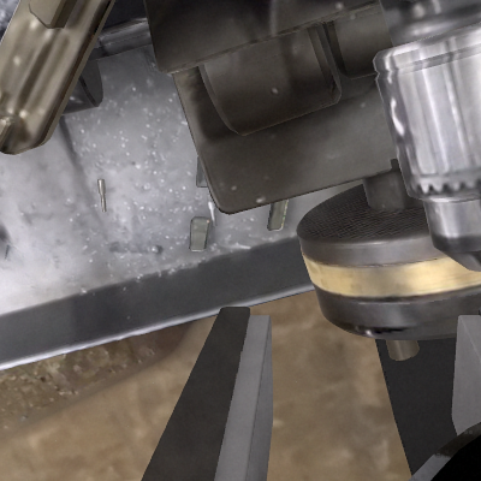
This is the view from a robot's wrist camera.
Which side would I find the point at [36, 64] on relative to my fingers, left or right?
left
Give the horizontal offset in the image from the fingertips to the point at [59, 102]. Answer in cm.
left: 8.8cm
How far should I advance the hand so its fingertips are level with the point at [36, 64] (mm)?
131mm
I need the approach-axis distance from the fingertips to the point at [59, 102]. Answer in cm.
13.0cm
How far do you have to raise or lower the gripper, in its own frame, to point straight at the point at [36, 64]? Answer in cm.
up: 3.4cm
